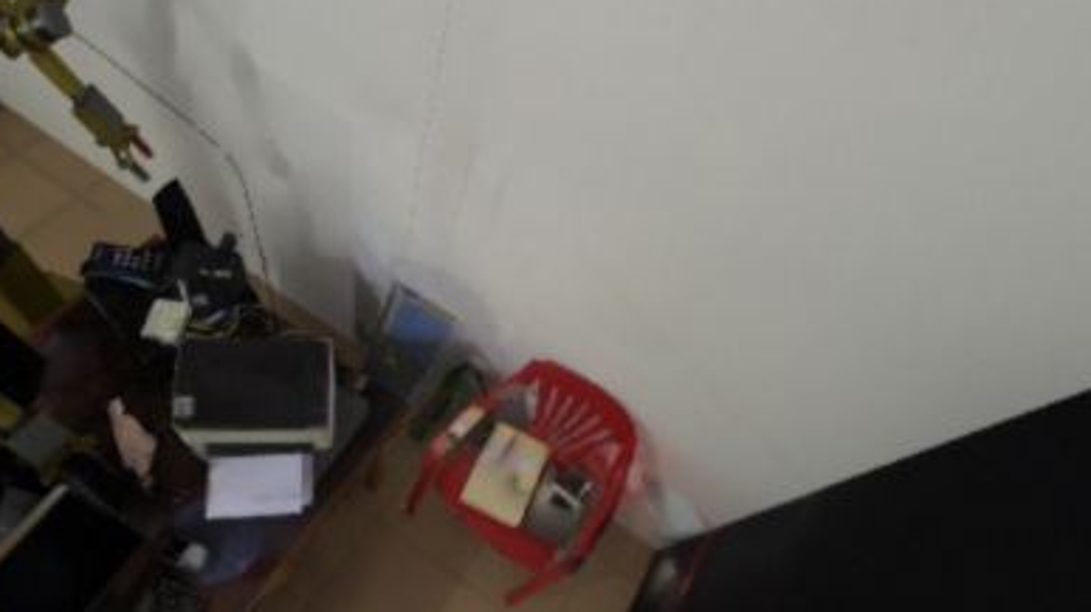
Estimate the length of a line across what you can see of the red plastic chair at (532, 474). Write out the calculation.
True size: about 62.0 cm
Edge pixels: (479, 534), (606, 392)
Size in the image = sqrt((606 - 479)^2 + (534 - 392)^2) = 191 px
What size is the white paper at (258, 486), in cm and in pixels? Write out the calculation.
True size: about 22.0 cm
Edge pixels: (208, 486), (301, 486)
Size in the image = 301 - 208 = 93 px
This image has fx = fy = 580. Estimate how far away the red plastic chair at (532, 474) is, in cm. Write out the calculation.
Depth = focal length * true size / size in the image = 580 * 62.0 / 191 = 188.3 cm
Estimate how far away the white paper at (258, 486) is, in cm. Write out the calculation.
Depth = focal length * true size / size in the image = 580 * 22.0 / 93 = 137.2 cm
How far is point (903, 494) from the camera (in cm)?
125.0
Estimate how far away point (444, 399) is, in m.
2.26
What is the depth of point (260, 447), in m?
1.43
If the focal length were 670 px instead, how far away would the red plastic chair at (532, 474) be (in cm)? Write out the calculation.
Depth = focal length * true size / size in the image = 670 * 62.0 / 191 = 217.5 cm
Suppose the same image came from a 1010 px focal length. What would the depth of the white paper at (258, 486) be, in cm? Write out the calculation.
Depth = focal length * true size / size in the image = 1010 * 22.0 / 93 = 238.9 cm
